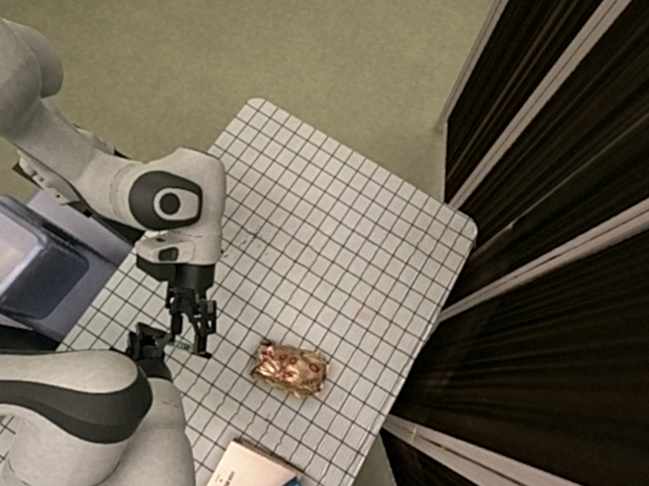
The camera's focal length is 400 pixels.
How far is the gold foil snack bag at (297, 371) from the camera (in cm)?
89.6
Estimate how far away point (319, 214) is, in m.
0.988
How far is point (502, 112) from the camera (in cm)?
119.3
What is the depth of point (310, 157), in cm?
102.2
